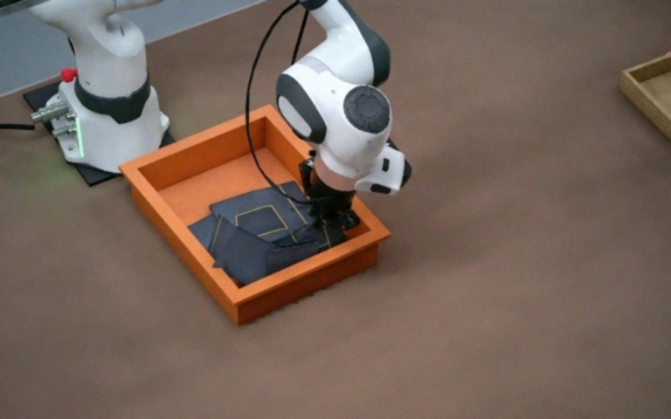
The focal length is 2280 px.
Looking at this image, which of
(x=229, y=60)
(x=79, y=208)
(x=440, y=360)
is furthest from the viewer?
(x=229, y=60)

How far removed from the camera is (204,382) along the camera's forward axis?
3407 mm

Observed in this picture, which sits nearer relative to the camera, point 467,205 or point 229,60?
point 467,205

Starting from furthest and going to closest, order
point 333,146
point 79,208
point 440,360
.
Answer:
point 79,208, point 440,360, point 333,146

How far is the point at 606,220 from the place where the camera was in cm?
367.0

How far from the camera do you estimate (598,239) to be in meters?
3.638

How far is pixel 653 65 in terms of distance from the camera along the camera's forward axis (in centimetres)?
389.8

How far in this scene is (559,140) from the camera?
3.807 meters

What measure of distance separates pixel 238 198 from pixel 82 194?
0.836 feet

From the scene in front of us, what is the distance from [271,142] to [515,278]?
0.480 m

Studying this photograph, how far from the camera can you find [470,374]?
342.5 centimetres

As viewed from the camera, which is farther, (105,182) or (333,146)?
(105,182)

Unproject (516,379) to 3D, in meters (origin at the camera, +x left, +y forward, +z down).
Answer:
(-0.271, 3.420, 0.254)

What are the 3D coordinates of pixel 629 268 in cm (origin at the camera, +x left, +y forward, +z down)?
(-46.2, 359.2, 9.3)

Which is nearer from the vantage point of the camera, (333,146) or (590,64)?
(333,146)

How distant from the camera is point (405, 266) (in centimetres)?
358.9

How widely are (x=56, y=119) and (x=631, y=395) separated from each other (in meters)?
1.079

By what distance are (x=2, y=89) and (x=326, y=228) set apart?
1.660 metres

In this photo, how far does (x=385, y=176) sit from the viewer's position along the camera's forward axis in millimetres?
3307

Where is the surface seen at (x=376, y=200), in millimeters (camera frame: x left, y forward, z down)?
(-66, 3697, -15)

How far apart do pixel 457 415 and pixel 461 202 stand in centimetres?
45.5

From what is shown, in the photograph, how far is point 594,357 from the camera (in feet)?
11.331

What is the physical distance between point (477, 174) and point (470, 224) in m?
0.121
